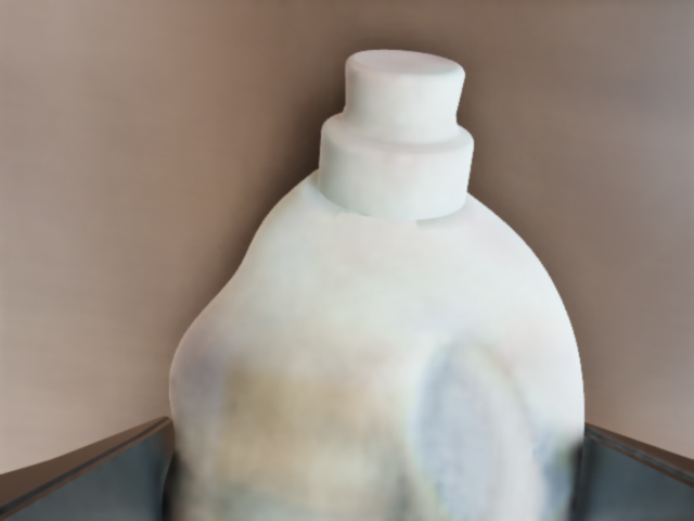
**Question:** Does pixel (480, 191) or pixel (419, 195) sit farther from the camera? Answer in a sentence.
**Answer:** Measured from the camera, the farther of pixel (480, 191) and pixel (419, 195) is pixel (480, 191).

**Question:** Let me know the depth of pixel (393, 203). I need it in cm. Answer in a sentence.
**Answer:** The photo places pixel (393, 203) at a depth of 8.9 centimeters.

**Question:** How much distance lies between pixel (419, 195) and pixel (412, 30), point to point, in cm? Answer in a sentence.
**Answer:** The real-world distance between pixel (419, 195) and pixel (412, 30) is approximately 3.0 centimeters.

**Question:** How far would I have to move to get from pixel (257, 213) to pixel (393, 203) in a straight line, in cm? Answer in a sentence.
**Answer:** The actual distance between pixel (257, 213) and pixel (393, 203) is close to 3.7 centimeters.

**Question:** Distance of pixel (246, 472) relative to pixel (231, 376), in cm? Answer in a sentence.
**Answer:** The distance from pixel (231, 376) to pixel (246, 472) is 1.5 centimeters.

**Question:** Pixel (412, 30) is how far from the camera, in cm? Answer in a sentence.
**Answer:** Pixel (412, 30) sits 10.6 centimeters from the camera.

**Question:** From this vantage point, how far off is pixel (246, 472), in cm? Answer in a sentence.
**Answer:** The range from the camera to pixel (246, 472) is 10.5 centimeters.

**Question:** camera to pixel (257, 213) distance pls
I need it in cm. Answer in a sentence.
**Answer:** Measured from the camera, pixel (257, 213) is 12.1 centimeters away.

